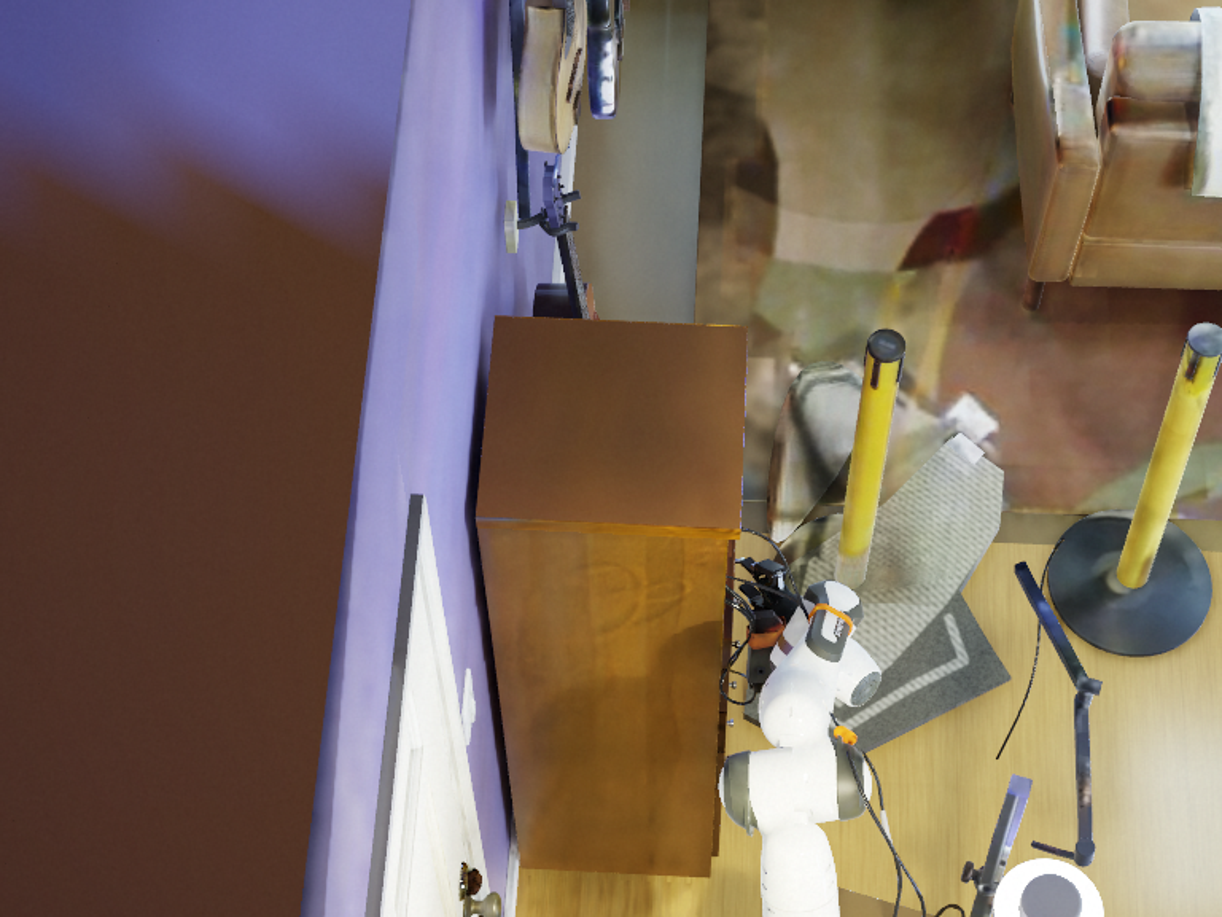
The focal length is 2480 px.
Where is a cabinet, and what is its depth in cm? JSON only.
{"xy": [643, 511], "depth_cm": 377.9}
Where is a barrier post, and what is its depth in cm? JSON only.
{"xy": [883, 374], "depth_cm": 451.2}
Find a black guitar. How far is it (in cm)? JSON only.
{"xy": [608, 34], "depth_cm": 408.5}
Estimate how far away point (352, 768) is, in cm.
267.8
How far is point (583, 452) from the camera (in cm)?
383.2
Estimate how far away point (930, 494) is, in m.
5.431
